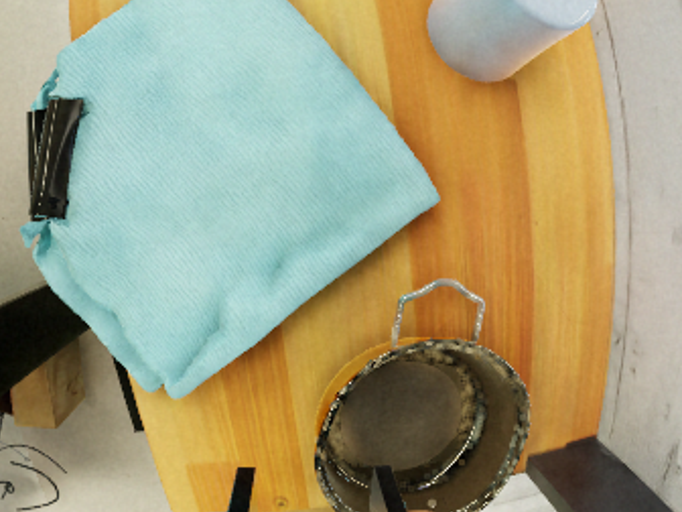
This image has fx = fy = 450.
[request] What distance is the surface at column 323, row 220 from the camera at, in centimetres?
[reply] Approximately 18cm
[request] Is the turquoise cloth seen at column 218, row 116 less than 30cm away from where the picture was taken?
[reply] Yes
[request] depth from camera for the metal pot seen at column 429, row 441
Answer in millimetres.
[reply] Approximately 210mm
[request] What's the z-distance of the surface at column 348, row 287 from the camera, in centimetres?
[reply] Approximately 20cm
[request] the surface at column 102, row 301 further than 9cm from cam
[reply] Yes
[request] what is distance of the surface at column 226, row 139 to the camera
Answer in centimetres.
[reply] Approximately 17cm
